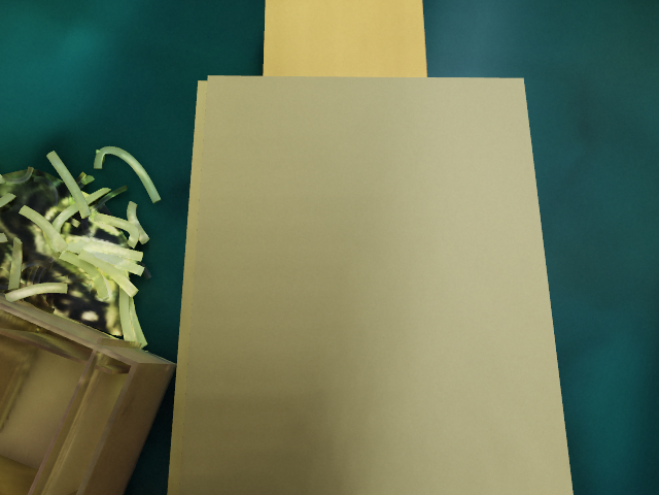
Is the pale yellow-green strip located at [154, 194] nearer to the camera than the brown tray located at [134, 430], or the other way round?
the brown tray
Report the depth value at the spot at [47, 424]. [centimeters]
31.2 centimeters
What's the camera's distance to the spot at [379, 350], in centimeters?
6.8 centimeters
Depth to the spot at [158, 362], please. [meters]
0.292 meters
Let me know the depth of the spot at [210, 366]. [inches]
2.6 inches
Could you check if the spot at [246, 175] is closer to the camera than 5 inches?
yes
